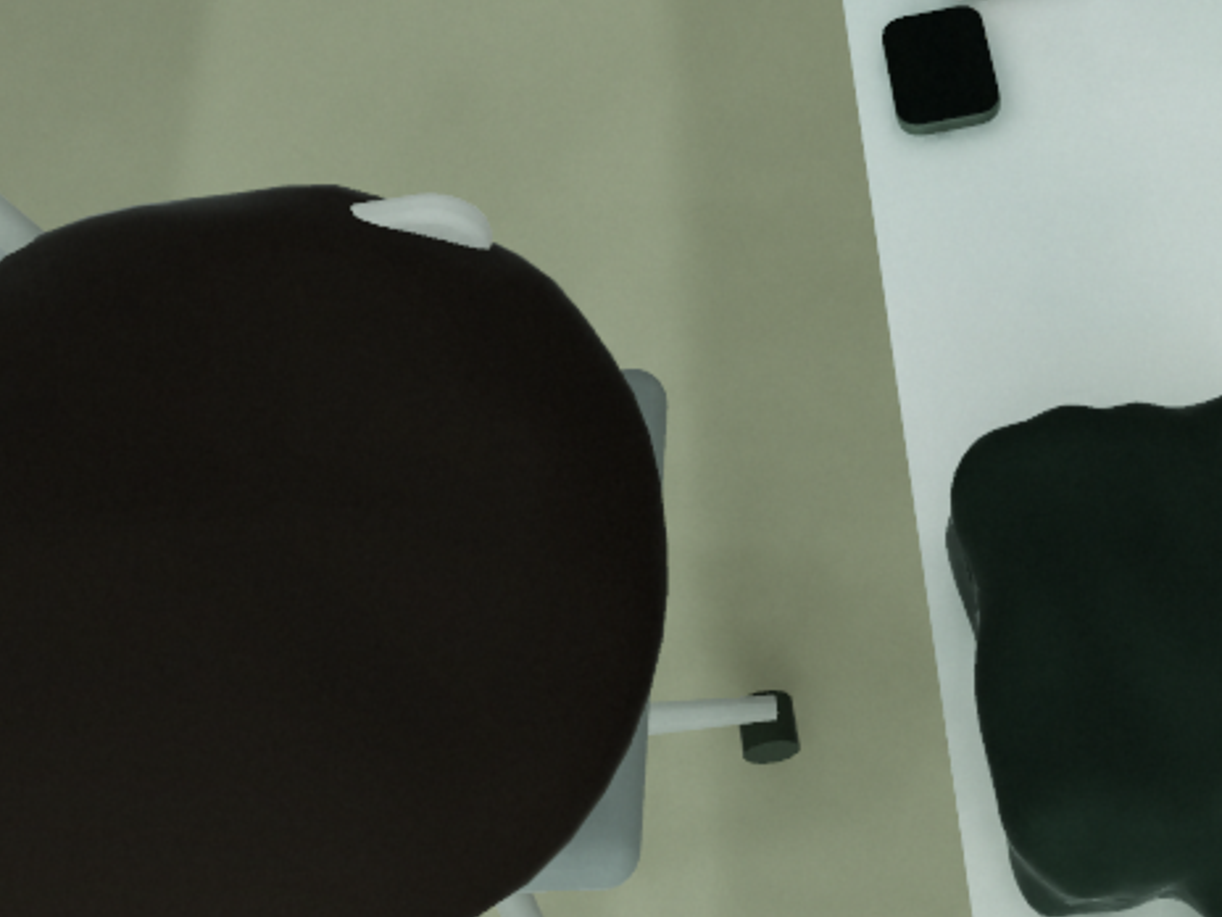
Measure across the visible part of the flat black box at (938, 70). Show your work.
Physical span ≈ 7.0 cm
Opposite edges: (890, 81), (992, 60)
Span in the image = √((992 − 890)² + (81 − 60)²) = 104 px
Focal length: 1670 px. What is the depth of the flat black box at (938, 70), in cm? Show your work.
Distance from the camera = focal length × physical span / span in the image = 1670 × 7.0 / 104 = 112.4 cm
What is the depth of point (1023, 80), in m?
1.139
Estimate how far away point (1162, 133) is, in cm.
109.5
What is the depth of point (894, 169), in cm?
111.7
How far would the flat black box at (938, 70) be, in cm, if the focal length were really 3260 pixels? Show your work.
Distance from the camera = focal length × physical span / span in the image = 3260 × 7.0 / 104 = 219.4 cm
